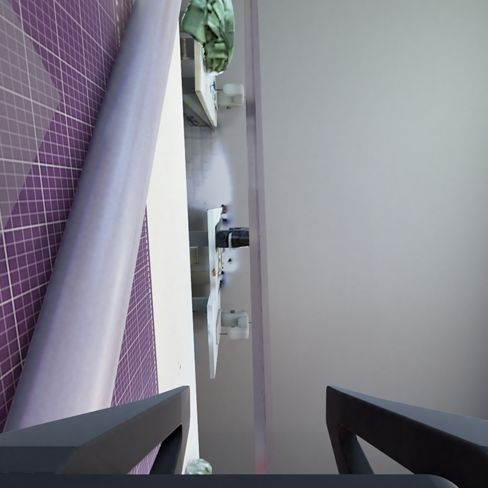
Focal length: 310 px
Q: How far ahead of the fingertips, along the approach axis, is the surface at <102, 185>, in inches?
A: 7.3in
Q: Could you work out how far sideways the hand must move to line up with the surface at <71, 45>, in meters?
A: 0.178m to the left
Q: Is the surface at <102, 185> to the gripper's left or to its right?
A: left
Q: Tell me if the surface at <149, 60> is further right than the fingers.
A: no
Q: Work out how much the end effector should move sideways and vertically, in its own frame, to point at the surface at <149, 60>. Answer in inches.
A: 5.0in to the left, 11.0in up
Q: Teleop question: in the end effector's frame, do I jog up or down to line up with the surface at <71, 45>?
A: up
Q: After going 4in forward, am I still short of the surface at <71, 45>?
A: yes
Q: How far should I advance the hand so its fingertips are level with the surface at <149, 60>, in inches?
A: 12.0in
